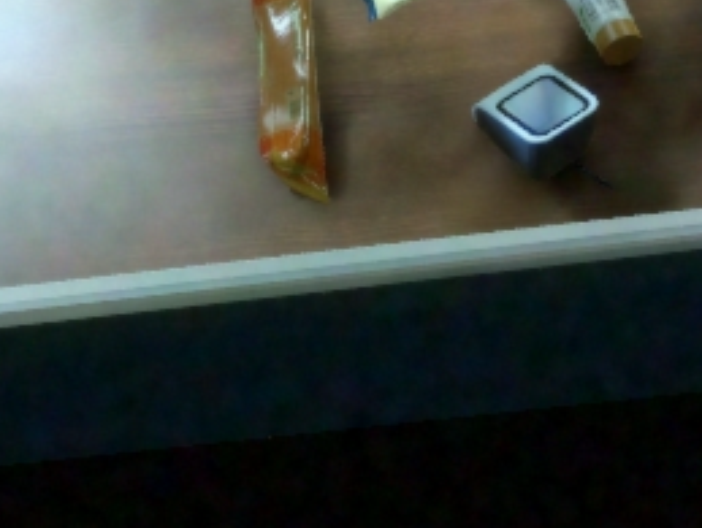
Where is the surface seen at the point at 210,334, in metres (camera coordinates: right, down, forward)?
(-0.114, 0.057, 1.558)

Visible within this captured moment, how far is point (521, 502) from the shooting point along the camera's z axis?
165.5cm

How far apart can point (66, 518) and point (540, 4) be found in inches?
34.00

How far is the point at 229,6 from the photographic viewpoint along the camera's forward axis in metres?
2.18

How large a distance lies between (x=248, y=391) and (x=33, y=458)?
0.18m

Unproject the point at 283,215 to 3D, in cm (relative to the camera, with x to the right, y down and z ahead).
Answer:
(-7.1, -5.1, 203.5)

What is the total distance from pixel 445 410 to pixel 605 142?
624 mm

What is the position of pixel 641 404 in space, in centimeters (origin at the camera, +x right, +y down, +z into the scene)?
(22.2, 10.7, 151.4)

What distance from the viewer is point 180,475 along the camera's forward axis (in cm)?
155.4

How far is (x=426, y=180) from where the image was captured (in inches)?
80.47

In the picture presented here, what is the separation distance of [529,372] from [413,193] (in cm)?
54.4

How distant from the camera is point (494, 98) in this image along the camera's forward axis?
6.620 ft

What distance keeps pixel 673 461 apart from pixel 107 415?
1.520ft

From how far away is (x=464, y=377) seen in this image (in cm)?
152.2

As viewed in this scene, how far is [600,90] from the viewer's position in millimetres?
2085

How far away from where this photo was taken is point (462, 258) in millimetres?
1544

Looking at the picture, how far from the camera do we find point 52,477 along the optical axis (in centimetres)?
153.9
